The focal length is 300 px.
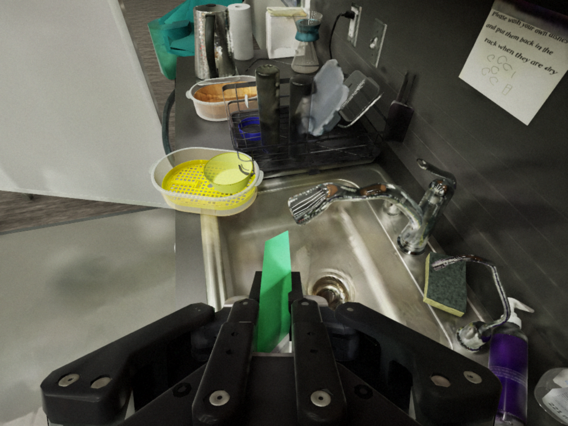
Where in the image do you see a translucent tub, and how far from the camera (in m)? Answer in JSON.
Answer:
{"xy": [202, 202], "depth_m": 0.663}

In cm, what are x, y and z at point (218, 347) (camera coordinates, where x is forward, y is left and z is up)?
(9.1, 2.0, -4.1)

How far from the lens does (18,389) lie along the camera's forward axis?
1.22 metres

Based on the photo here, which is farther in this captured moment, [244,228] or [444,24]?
[244,228]

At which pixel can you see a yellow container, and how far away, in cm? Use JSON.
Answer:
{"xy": [178, 168], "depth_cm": 77.5}

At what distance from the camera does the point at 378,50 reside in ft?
2.75

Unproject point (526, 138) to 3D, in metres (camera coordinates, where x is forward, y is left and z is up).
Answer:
(0.482, -0.390, 0.119)

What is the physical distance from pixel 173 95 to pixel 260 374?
1.36m

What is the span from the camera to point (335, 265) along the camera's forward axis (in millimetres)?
762

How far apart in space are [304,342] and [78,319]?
67.20 inches

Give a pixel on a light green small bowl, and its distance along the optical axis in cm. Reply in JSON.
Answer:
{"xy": [221, 171], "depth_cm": 76.3}

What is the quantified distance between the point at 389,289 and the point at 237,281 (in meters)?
0.35

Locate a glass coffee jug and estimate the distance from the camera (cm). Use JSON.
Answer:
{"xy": [306, 33], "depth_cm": 110.0}

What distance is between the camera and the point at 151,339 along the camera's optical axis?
103 mm

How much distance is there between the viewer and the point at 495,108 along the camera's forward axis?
0.53m

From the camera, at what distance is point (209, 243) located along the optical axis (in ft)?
2.11

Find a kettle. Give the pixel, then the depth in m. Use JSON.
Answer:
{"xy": [213, 26], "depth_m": 0.959}

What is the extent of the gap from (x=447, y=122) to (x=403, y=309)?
0.41 meters

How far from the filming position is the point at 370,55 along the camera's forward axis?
88.4 centimetres

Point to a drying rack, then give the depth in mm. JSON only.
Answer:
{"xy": [285, 130], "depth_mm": 908}

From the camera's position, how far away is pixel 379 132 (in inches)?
28.43

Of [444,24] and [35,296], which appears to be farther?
[35,296]

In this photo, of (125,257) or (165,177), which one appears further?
(125,257)
